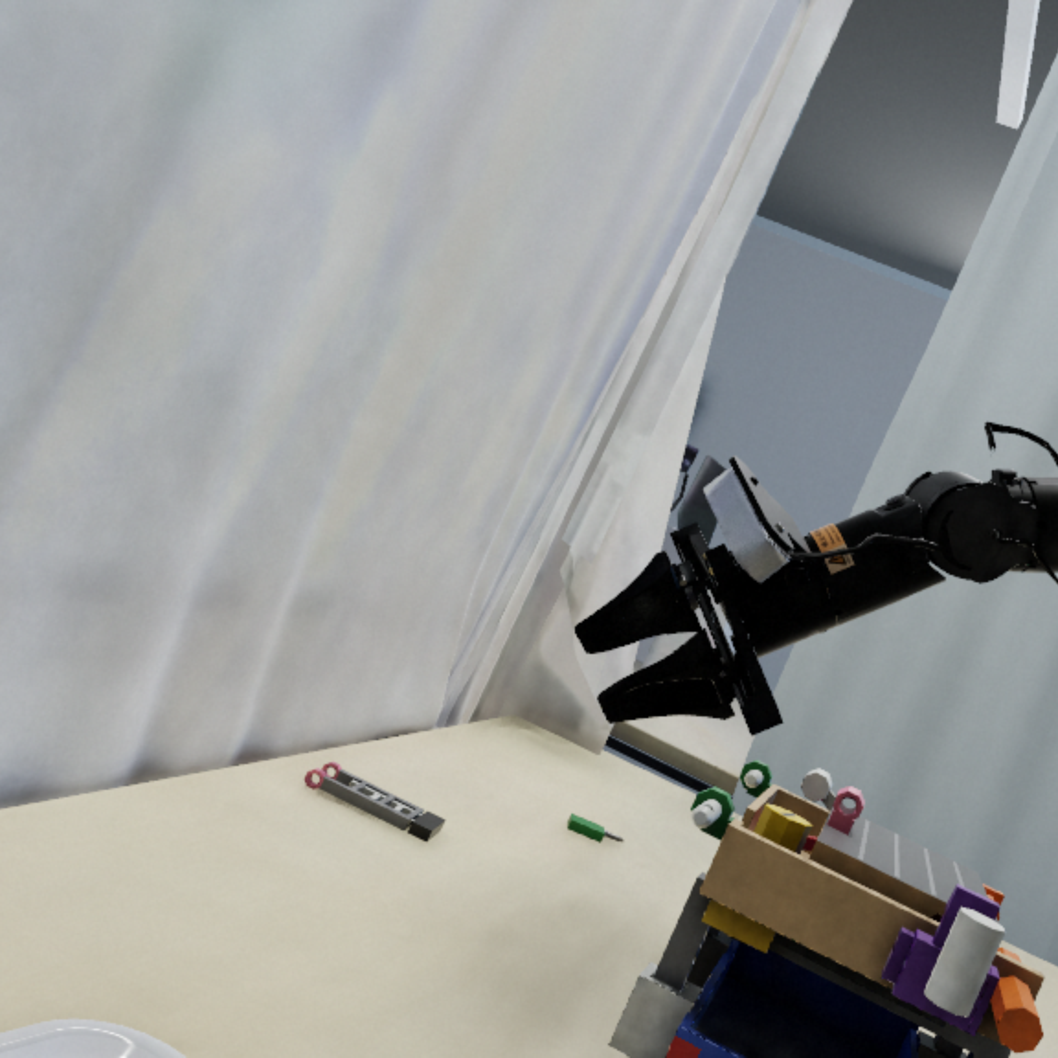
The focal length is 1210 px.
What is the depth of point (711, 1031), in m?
0.515
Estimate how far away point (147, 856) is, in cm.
55.7
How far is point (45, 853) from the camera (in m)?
0.515
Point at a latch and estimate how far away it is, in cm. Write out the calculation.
Pixel: (954, 972)
Endpoints: (931, 1015), (982, 896)
Span in pixels = sqrt((982 - 931)^2 + (1015 - 896)^2) = 129 px
Real span ≈ 4.5 cm
Depth = focal length * real span / span in pixels = 1210 * 4.5 / 129 = 42.2 cm
